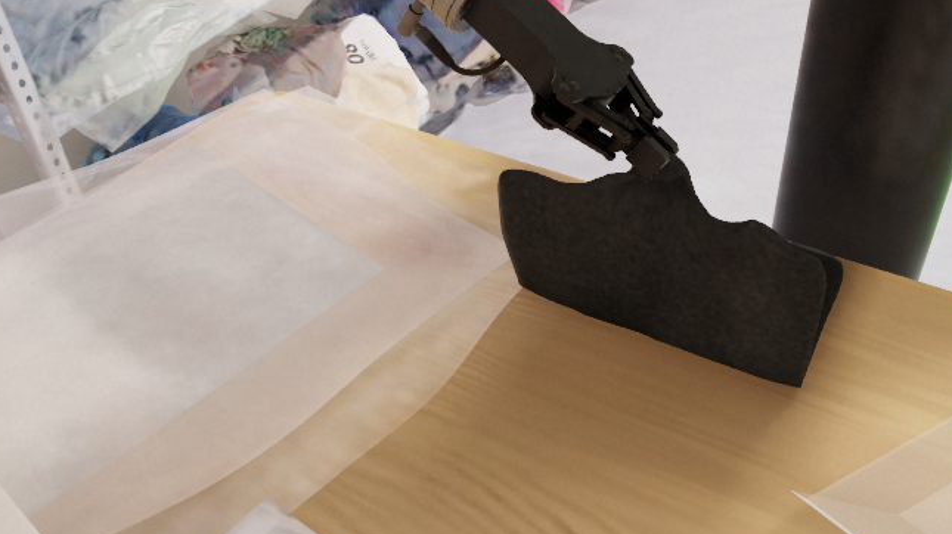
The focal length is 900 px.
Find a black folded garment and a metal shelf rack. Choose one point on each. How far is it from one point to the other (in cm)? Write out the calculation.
Black folded garment: at (740, 306), depth ≈ 54.4 cm
Metal shelf rack: at (34, 124), depth ≈ 118.9 cm
Gap in the image plane ≈ 77.1 cm
Depth gap = 118.9 - 54.4 = 64.5 cm
Total distance = √(gap in the image plane² + depth gap²) = √(77.1² + 64.5²) = 100.5 cm
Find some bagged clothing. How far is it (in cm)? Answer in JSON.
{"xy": [39, 61], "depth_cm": 117.8}
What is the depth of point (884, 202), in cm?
69.0
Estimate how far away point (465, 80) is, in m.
2.023
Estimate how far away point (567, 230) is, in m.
0.569
